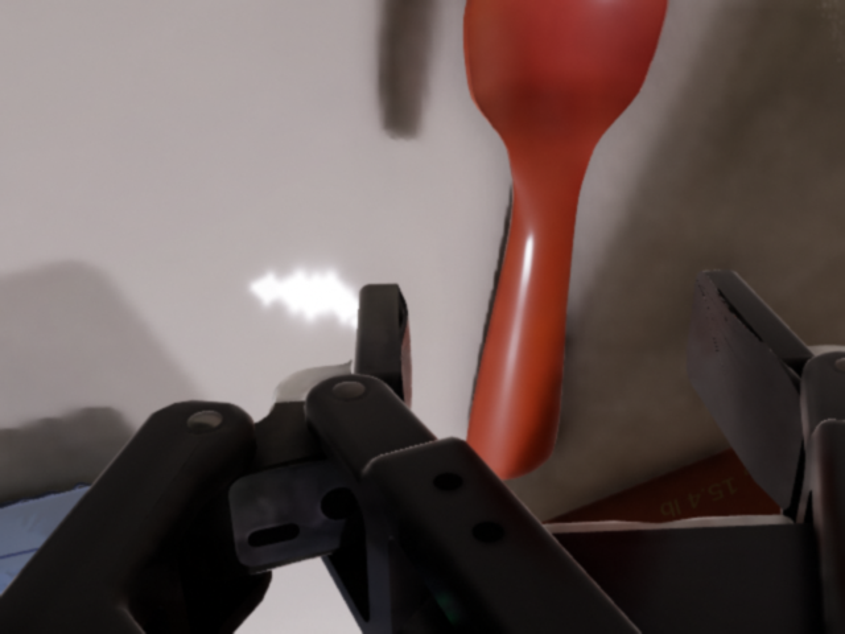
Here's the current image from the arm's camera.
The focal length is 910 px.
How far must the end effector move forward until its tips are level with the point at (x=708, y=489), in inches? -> Roughly 1.6 inches
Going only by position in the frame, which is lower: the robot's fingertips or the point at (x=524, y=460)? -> The point at (x=524, y=460)
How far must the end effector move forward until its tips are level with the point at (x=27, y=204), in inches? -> Roughly 0.8 inches
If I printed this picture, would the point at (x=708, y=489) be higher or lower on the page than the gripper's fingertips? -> Lower
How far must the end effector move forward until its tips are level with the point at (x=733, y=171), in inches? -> Roughly 0.8 inches
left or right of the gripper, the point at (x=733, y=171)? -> Right
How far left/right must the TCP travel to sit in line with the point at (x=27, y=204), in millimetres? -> Left 99 millimetres
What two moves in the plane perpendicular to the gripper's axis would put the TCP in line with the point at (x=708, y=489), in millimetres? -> Right 55 millimetres, then down 70 millimetres
